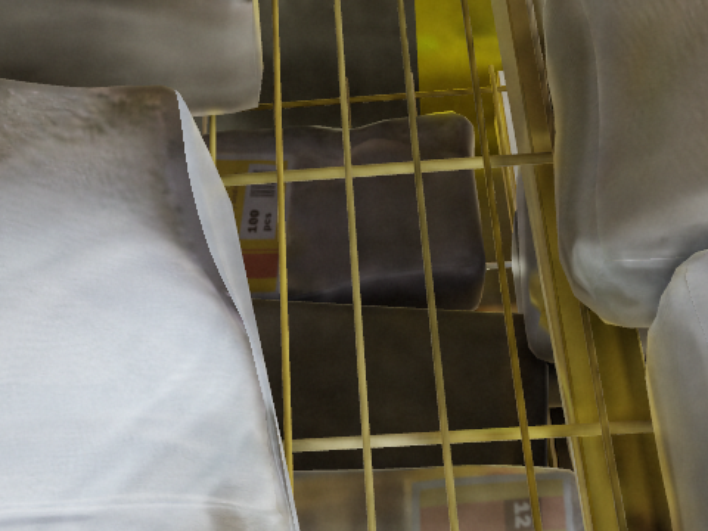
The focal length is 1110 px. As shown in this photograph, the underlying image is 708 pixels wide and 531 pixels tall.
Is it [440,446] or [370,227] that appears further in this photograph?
[370,227]

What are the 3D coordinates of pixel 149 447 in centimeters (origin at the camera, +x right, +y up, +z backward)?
(-5.7, -5.1, -31.3)

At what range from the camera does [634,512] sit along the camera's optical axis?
13.66 inches

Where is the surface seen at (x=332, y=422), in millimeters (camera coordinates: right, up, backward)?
(-11, -83, -590)

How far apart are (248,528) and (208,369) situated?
1.88 inches

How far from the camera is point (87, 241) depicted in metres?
0.315

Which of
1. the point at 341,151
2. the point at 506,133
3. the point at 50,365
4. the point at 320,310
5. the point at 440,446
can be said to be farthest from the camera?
the point at 506,133

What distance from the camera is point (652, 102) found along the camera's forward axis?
0.339m

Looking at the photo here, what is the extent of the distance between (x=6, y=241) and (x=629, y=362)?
0.663 ft

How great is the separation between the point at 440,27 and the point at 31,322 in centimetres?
50.7

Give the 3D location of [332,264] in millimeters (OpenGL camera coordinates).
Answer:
(-12, 0, -641)

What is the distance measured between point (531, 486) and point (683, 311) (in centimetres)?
7.8

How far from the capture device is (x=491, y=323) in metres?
0.610

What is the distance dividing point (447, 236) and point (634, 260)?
1.044 ft

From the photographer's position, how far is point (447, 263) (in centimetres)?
63.3

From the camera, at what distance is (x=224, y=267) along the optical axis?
0.336 m

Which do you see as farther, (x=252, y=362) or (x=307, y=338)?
(x=307, y=338)

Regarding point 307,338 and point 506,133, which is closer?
point 307,338

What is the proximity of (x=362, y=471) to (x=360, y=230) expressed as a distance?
180 mm

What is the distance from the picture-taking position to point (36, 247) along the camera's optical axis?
12.22 inches

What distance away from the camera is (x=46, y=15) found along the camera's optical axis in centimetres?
37.5

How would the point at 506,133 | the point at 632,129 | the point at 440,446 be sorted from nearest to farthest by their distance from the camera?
the point at 632,129, the point at 440,446, the point at 506,133

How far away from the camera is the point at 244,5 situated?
38.0 centimetres
